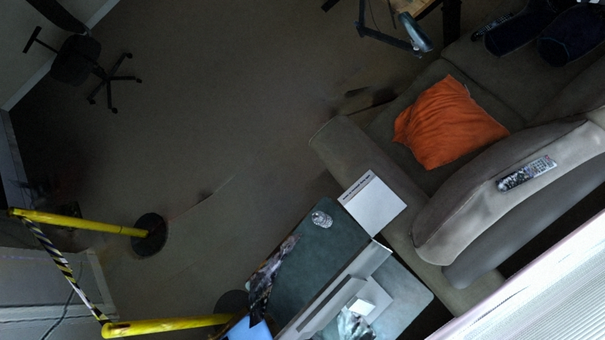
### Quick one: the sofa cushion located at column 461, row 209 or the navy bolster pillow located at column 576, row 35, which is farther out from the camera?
navy bolster pillow

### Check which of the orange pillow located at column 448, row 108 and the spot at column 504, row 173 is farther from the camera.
orange pillow located at column 448, row 108

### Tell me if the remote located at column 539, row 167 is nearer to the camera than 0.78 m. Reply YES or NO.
NO

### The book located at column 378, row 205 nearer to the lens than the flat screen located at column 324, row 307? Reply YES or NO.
NO

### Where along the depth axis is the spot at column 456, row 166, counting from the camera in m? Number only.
1.76

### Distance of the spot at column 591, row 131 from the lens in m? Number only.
1.22

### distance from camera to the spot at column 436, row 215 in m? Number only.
1.35

